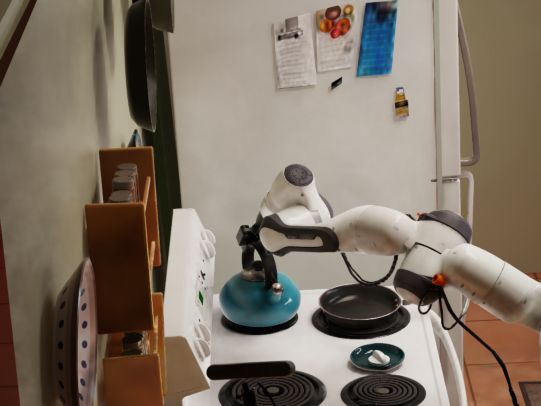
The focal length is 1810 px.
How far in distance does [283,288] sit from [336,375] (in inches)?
12.89

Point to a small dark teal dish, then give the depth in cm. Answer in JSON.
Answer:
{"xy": [395, 354], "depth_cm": 430.2}

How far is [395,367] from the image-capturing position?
4255 mm

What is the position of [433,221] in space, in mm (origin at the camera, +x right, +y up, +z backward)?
(356, -40, -3943)

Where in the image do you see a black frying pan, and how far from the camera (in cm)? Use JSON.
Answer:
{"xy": [366, 311], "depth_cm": 452.7}

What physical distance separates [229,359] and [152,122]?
0.783 m

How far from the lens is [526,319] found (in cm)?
390.4

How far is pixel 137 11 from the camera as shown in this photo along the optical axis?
3.645 m

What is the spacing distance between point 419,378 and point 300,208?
48.1 centimetres

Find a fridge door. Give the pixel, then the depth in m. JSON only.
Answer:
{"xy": [451, 197], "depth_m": 4.843}

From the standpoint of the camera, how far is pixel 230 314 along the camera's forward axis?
176.03 inches

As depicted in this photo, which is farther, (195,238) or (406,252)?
(195,238)

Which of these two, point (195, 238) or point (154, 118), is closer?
point (154, 118)

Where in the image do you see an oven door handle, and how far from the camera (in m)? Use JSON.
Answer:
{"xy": [453, 356], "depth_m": 4.435}

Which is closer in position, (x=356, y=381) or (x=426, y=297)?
(x=426, y=297)

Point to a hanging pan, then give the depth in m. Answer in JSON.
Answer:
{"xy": [141, 21], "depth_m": 3.617}

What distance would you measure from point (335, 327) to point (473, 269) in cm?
70.2

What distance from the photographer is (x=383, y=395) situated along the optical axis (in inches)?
161.81

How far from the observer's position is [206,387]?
3940 mm

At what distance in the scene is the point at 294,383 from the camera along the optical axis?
419.5 centimetres

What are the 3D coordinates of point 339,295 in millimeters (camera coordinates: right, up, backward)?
(176, -234, -4584)

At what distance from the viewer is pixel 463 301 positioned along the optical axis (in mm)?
4981
